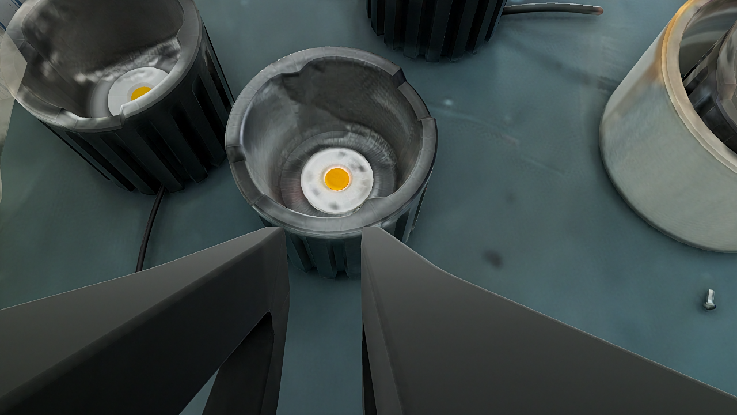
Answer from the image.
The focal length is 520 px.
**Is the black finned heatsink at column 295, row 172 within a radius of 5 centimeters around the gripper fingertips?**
no

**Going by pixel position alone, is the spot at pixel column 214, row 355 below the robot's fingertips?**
Yes.

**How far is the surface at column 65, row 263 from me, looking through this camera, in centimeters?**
19.1 centimeters.

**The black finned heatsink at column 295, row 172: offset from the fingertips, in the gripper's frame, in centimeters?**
The TCP reaches the black finned heatsink at column 295, row 172 after a tool-frame translation of 1.9 centimeters to the left, 2.4 centimeters down and 9.6 centimeters forward.

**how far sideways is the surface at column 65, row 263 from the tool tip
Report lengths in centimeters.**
Probably 10.5 centimeters to the left.

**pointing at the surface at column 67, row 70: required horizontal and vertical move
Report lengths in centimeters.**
Move 9.8 centimeters to the left and 0.7 centimeters up.

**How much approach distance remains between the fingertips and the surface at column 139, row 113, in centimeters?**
7.6 centimeters forward.

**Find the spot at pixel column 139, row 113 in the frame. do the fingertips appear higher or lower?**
The fingertips are lower in the frame.

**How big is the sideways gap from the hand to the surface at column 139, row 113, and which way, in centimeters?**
6.0 centimeters to the left, approximately.

